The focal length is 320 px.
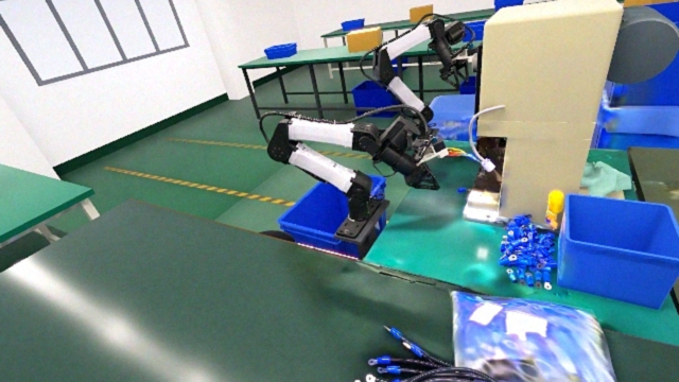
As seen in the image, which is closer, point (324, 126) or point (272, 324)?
point (272, 324)

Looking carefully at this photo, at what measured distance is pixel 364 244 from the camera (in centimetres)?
107.0

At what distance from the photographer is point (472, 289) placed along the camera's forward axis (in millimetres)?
747

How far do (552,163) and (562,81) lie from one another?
19.6 centimetres

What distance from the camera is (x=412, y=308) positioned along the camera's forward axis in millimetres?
731

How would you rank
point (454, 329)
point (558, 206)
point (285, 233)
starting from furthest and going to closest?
1. point (285, 233)
2. point (558, 206)
3. point (454, 329)

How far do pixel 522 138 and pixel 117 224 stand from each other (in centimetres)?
144.2

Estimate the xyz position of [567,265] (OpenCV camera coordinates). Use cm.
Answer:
(47.6, 15.6, 67.7)

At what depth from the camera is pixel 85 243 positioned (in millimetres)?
1204

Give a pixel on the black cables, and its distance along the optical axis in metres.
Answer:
[438,370], 0.574 metres

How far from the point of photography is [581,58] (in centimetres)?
64.7

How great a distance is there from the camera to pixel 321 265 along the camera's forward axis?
89.5 centimetres

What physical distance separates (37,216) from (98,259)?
2.205 feet

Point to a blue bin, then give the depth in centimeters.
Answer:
(623, 240), 75.5 centimeters

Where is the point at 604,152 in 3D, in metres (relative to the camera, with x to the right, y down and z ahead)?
(0.929, -0.136, 1.136)

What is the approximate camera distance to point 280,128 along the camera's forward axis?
87.5 centimetres

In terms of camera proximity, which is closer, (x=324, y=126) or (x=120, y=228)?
(x=324, y=126)

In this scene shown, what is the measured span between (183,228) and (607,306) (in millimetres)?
1233

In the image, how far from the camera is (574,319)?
0.62 meters
